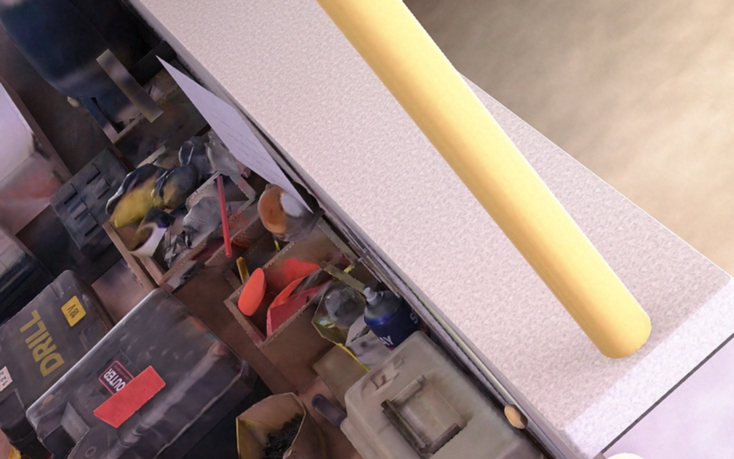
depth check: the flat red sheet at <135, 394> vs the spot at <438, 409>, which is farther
the flat red sheet at <135, 394>
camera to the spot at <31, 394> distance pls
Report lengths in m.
~3.56 meters
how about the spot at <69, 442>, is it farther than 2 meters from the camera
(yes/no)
yes
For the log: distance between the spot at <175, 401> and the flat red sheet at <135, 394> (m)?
~0.08 meters
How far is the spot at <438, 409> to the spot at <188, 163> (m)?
~1.15 meters
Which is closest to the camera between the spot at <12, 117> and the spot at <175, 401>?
the spot at <175, 401>
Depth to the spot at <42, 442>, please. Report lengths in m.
~3.31 meters
